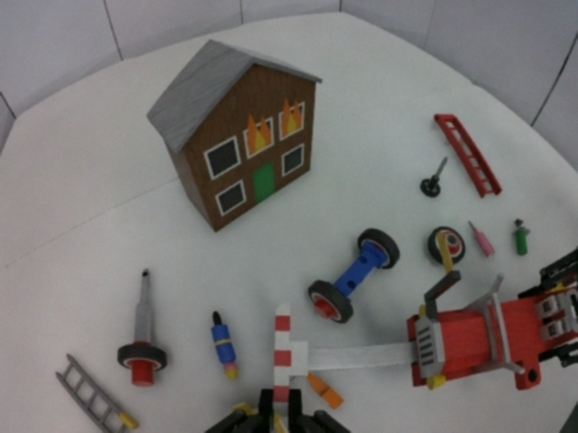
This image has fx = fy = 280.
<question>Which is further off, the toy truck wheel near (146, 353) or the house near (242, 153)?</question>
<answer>the house</answer>
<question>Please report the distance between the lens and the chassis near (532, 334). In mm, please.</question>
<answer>145 mm</answer>
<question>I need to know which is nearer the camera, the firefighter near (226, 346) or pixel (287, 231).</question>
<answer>the firefighter near (226, 346)</answer>
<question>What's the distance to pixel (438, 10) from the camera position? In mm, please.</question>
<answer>568 mm</answer>
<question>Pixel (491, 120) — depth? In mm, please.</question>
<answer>476 mm</answer>
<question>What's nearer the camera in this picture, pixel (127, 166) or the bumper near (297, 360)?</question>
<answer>the bumper near (297, 360)</answer>
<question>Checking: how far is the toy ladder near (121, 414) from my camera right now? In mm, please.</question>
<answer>186 mm</answer>
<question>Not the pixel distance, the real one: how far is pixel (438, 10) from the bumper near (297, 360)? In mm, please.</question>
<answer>894 mm</answer>
